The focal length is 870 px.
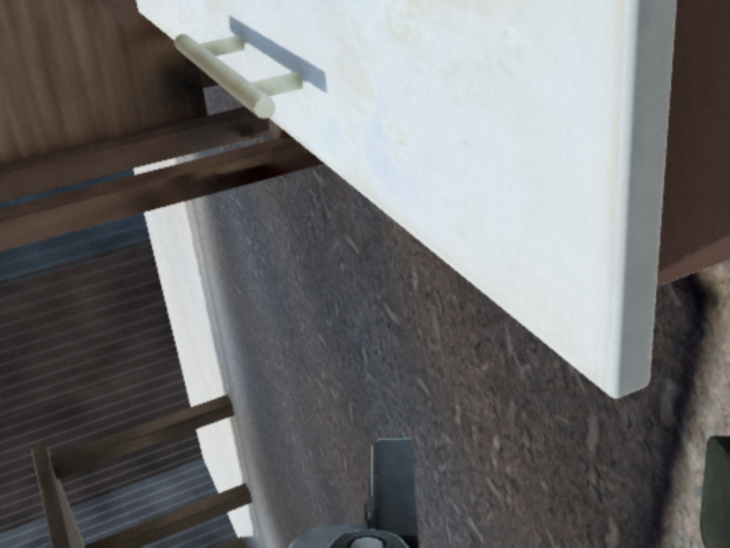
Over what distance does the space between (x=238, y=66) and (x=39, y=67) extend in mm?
910

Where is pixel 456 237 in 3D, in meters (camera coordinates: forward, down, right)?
(0.328, -0.014, 0.035)

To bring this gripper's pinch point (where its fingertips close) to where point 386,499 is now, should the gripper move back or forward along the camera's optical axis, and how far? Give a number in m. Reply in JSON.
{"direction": "back", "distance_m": 0.030}

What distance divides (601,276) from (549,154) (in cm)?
3.9

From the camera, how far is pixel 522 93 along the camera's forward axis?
0.845 ft

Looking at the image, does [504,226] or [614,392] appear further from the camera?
[504,226]

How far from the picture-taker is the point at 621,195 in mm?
229

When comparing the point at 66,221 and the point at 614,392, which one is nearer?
the point at 614,392

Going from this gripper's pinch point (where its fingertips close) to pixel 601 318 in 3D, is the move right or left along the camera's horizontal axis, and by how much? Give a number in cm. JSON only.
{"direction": "right", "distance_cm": 3.4}

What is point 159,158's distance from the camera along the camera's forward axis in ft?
4.754

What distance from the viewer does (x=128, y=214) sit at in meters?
1.299

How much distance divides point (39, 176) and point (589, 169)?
1282 mm

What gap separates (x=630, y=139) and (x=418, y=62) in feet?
0.373

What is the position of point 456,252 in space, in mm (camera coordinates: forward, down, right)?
(332, -8, 35)

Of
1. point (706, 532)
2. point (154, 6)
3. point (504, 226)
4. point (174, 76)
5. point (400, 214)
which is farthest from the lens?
point (174, 76)

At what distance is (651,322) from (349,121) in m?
0.188

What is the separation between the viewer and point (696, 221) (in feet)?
1.024

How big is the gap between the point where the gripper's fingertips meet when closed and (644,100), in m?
0.103

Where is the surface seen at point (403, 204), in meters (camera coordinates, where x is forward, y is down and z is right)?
(0.367, -0.029, 0.016)

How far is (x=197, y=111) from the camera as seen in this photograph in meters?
1.476

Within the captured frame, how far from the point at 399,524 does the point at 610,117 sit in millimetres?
136

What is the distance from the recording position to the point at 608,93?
0.221 meters

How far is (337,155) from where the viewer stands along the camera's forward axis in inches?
16.72

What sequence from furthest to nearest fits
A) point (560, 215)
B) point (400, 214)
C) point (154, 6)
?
1. point (154, 6)
2. point (400, 214)
3. point (560, 215)

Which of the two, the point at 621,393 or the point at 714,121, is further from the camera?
the point at 714,121

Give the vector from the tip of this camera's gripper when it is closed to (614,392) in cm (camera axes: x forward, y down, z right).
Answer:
(9.6, -0.3, 3.9)

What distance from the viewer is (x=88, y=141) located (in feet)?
4.669
